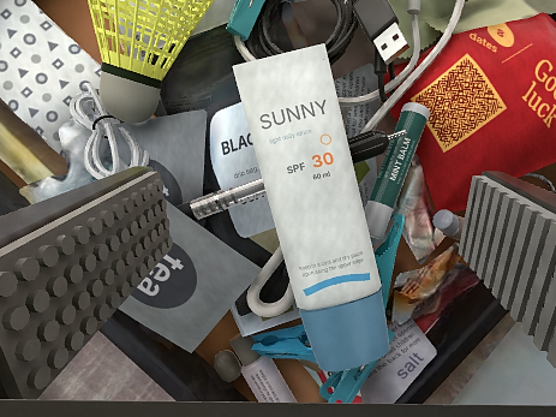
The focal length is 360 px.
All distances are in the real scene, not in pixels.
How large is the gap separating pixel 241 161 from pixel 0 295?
15.2cm

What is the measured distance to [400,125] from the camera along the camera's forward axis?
18.3 centimetres

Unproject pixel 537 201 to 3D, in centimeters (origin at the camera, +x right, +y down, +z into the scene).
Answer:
(5.0, -0.1, 6.4)

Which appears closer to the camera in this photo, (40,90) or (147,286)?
(147,286)

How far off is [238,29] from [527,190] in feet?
0.531

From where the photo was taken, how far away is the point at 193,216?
7.04 inches

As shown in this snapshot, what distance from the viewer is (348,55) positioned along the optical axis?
0.750 feet

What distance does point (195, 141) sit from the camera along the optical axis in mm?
189

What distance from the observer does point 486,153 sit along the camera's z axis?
0.182 meters

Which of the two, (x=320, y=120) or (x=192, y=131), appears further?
(x=192, y=131)

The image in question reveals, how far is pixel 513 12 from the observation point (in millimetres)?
202

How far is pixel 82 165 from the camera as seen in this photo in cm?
21.8

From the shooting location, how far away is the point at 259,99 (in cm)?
16.8

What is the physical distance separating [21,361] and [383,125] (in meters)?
0.214

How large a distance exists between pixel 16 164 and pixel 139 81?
0.121 meters

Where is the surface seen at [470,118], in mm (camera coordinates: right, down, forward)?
(102, -48, 182)

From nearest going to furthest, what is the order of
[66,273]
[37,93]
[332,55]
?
1. [66,273]
2. [332,55]
3. [37,93]
